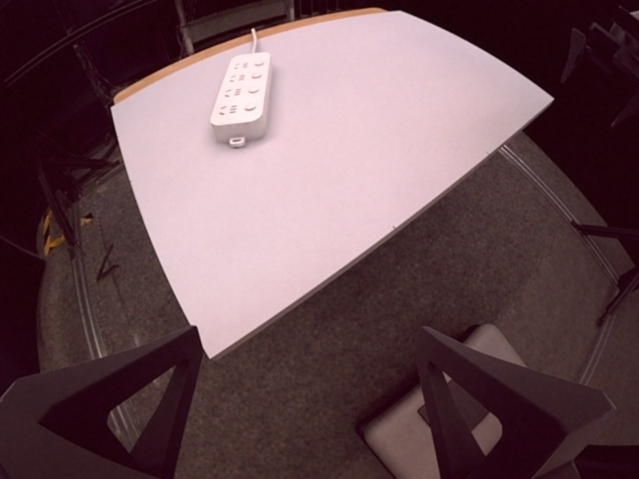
<question>Determine whether the white power strip at (246, 120) is located at a distance greater than 0.71 m from the camera. Yes or no?</question>
<answer>no</answer>
<question>How far does the camera sit from pixel (518, 141)? Answer in a sentence.</question>
<answer>Pixel (518, 141) sits about 1.314 m away.</answer>
<question>Q: distance between the white power strip at (246, 120) and pixel (136, 399)? Answer in a sentence.</question>
<answer>My estimate is 0.943 m.</answer>
